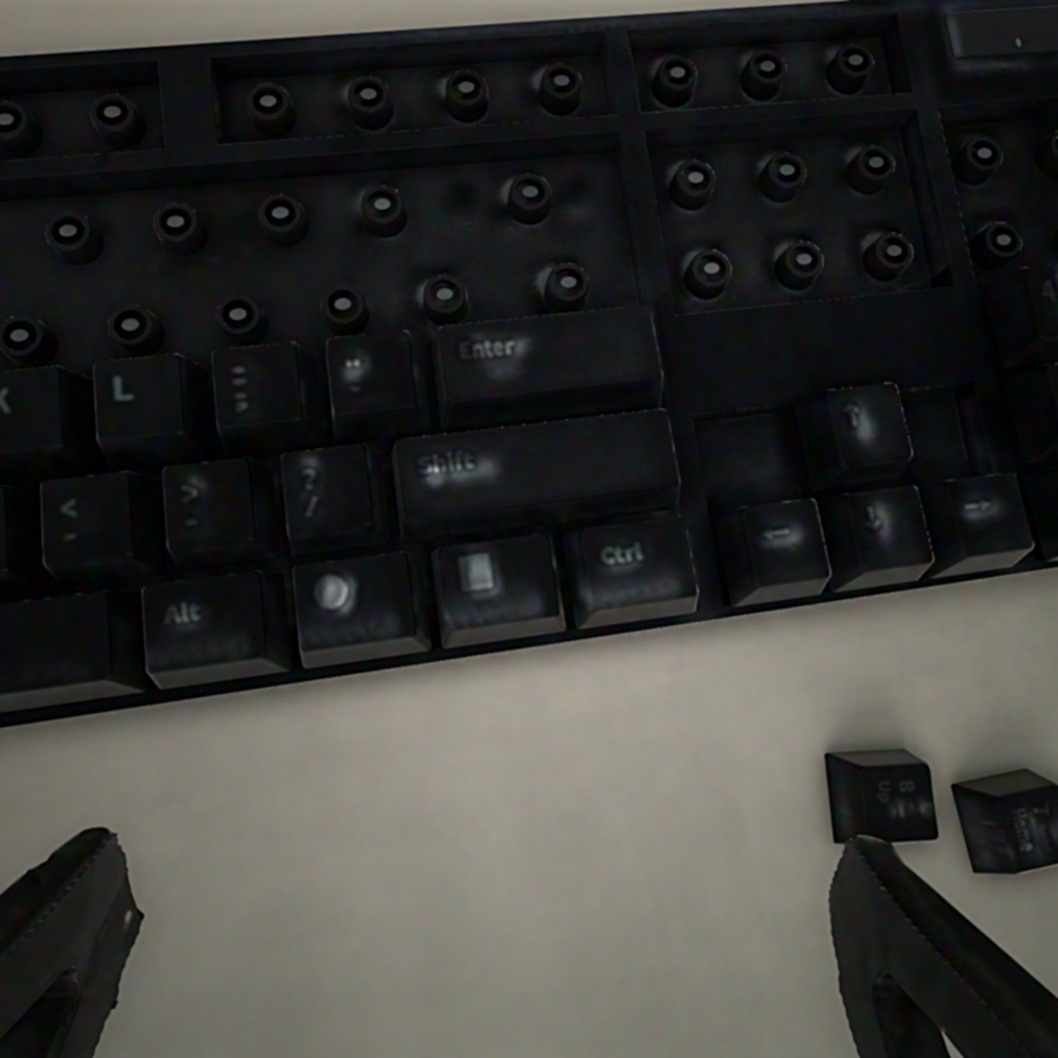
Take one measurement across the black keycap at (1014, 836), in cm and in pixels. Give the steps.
Actual size ≈ 1.9 cm
Endpoints: (1001, 773), (1022, 872)
Size in pixels = √((1022 − 1001)² + (872 − 773)²) = 101 px
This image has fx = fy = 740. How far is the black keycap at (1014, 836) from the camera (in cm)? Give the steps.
Depth = focal length × actual size / size in pixels = 740 × 1.9 / 101 = 13.9 cm
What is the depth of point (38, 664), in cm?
11.7
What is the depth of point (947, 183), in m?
0.151
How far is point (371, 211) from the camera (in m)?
0.147
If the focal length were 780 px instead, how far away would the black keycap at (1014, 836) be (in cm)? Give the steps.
Depth = focal length × actual size / size in pixels = 780 × 1.9 / 101 = 14.7 cm
